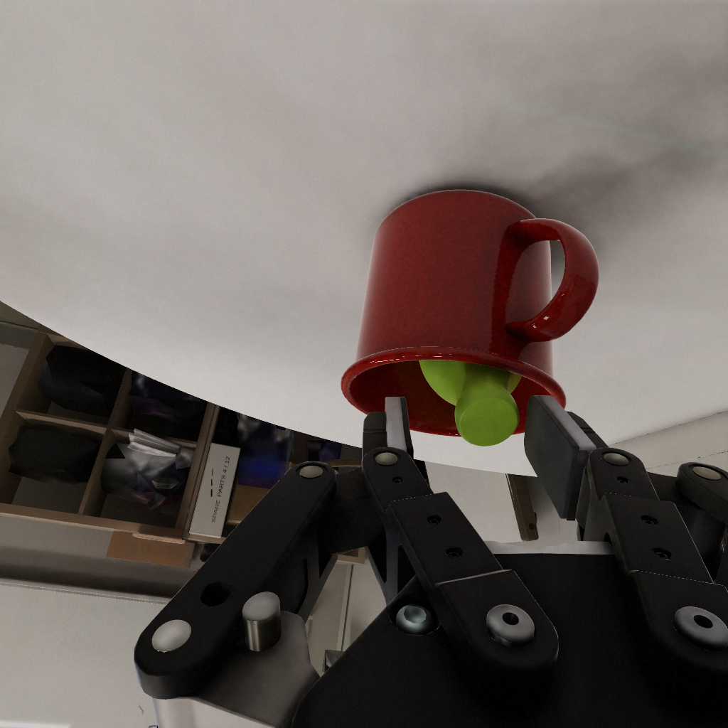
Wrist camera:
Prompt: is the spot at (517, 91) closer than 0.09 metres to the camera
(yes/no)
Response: No.

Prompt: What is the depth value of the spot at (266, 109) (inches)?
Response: 7.5 inches or so.

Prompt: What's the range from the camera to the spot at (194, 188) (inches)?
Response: 9.3 inches or so.

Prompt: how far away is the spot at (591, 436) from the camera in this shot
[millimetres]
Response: The camera is 144 millimetres from the spot at (591, 436).

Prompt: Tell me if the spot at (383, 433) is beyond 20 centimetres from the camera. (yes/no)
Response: No.

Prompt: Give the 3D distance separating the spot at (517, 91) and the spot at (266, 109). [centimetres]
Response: The distance is about 9.1 centimetres.

